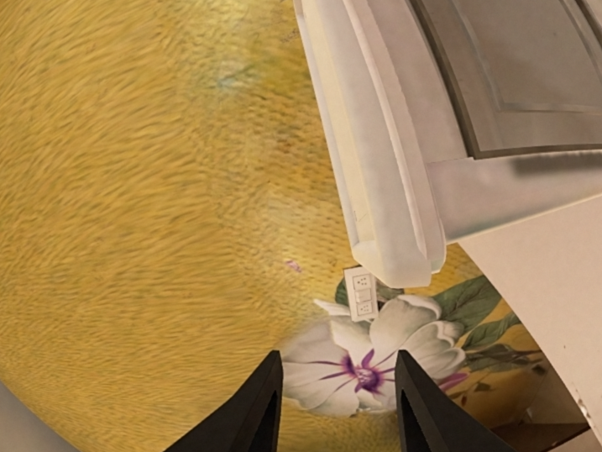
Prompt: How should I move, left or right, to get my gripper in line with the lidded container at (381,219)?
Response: Right.

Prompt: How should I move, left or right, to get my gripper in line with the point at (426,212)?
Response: Right.

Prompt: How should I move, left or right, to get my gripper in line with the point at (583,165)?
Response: Right.

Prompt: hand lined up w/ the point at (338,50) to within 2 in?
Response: No.

